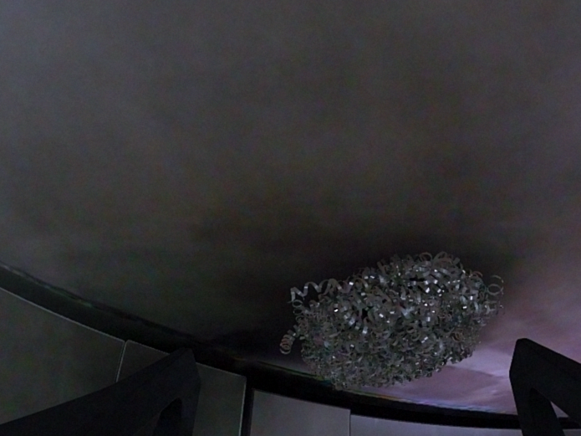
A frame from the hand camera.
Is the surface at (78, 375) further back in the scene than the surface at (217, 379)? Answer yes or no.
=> No.
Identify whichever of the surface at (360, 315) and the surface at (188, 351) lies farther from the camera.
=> The surface at (188, 351).
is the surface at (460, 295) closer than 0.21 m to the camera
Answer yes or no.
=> Yes.
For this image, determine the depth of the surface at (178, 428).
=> 0.100 m.
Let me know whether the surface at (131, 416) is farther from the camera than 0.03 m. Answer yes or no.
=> Yes.
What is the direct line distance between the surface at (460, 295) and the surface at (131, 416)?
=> 0.077 m.
